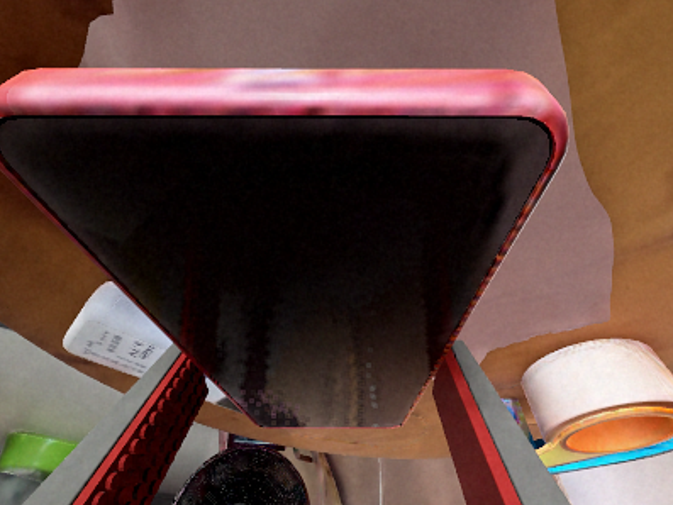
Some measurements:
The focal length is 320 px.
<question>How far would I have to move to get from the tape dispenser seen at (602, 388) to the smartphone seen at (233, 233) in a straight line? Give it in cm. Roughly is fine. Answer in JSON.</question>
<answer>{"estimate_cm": 25}</answer>
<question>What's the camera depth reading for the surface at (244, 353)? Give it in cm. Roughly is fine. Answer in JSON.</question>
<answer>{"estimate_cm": 9}</answer>
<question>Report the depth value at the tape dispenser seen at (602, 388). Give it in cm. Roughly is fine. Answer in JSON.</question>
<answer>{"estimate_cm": 19}</answer>
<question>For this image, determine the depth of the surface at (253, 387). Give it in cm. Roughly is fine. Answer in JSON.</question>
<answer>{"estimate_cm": 11}</answer>
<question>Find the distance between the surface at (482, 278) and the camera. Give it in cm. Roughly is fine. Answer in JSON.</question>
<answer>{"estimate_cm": 6}</answer>
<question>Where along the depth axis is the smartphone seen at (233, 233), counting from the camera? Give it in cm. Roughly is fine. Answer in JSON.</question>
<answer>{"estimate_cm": 5}</answer>
